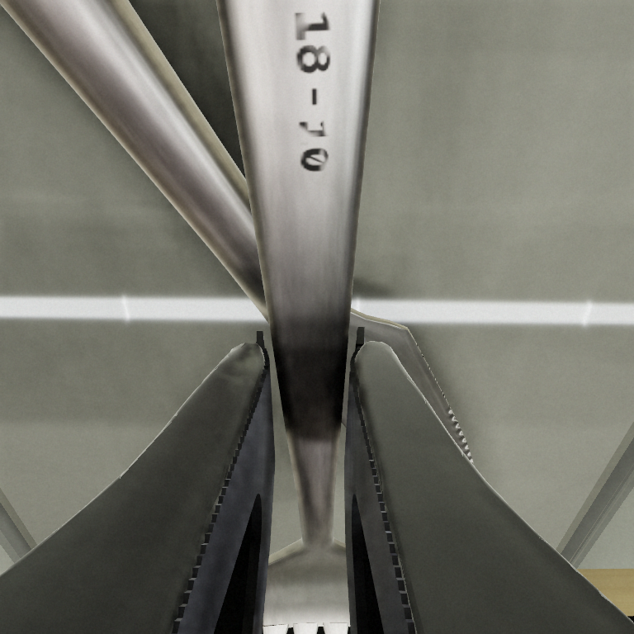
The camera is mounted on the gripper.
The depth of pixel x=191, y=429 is 2.6 inches.
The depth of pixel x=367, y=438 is 2.6 inches.
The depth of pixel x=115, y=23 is 3.1 inches.
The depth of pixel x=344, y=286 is 3.0 inches.
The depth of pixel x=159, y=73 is 3.3 inches.
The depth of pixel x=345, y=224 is 2.8 inches.
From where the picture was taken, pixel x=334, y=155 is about 2.6 inches away.
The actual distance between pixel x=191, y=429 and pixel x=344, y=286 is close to 0.9 inches.
